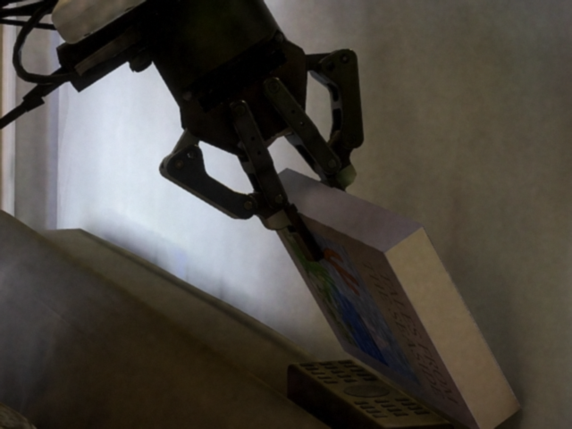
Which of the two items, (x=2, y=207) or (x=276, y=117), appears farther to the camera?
(x=2, y=207)

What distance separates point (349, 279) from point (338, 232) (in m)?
0.051

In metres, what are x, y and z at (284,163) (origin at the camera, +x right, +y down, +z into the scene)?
(-0.001, -0.037, 1.370)

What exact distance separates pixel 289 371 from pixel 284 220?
4.77 inches

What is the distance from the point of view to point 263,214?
3.630 feet

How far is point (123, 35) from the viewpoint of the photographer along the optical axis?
3.585 ft

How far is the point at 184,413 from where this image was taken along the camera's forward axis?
1.099 metres

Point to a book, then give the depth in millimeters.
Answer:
(377, 260), 1016 millimeters

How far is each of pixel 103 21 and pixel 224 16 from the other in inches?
3.05

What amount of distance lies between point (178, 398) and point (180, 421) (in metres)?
0.026

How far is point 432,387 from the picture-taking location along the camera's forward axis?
1.077 metres

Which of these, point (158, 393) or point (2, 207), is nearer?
point (158, 393)

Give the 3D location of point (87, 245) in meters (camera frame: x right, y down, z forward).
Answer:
(-0.186, 0.029, 1.762)

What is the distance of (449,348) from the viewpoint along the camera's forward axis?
3.355ft

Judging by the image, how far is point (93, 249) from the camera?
5.695 ft

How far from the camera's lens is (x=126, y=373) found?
119.8 centimetres

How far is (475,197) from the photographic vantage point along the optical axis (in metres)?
1.095

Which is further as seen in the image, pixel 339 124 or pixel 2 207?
pixel 2 207
